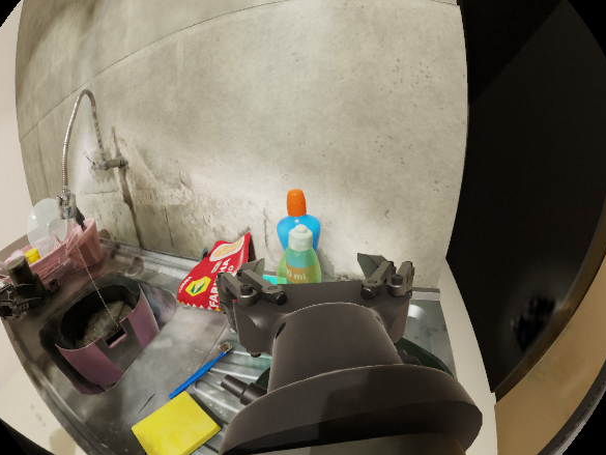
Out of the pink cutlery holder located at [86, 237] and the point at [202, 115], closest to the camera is the point at [202, 115].
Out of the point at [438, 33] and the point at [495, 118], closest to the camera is the point at [438, 33].
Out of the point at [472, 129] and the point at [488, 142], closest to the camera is the point at [488, 142].
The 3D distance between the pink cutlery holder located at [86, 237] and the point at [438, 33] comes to 1.042 metres.
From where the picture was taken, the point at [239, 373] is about 0.351 metres away.
